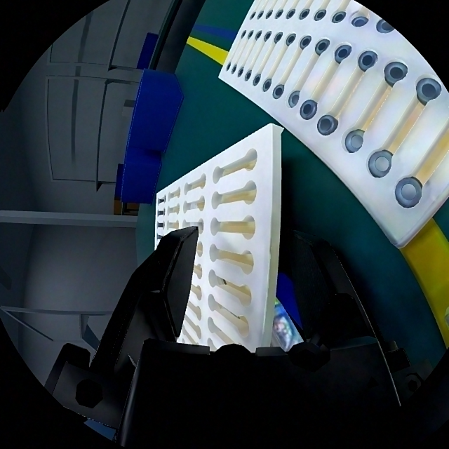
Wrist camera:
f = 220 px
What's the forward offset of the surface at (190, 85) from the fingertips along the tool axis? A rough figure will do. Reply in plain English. 27 cm ahead.
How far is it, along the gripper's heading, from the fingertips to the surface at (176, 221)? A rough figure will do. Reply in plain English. Roughly 8 cm.
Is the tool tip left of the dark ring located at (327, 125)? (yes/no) Yes
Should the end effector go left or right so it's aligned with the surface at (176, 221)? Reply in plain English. It's left for the surface at (176, 221).
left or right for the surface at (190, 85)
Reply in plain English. From what I can see, left.
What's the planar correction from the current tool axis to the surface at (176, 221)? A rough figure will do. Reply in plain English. It's 6 cm left and 4 cm down.
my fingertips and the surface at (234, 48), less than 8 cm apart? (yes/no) No
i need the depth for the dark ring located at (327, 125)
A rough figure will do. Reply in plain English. I'd estimate 8 cm.
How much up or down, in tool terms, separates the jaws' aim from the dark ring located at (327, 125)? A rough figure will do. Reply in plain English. That's 5 cm up, gripper frame.
